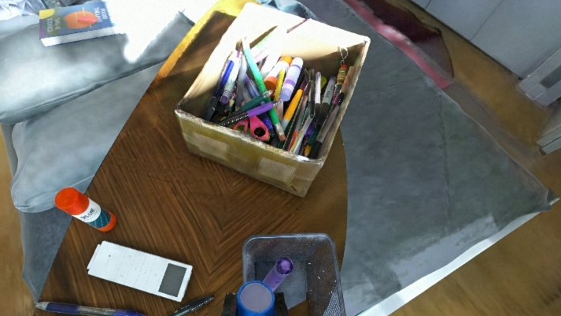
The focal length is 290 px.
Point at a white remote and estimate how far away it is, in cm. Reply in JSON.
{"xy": [131, 269], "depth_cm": 38.0}
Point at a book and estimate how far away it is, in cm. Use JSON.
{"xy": [53, 29], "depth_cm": 87.5}
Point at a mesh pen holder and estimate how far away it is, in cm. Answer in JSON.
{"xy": [297, 283], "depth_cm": 38.6}
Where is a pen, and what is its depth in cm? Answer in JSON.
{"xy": [337, 101], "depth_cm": 42.3}
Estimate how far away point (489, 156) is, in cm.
96.9
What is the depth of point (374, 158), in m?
0.99
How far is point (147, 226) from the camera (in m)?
0.42
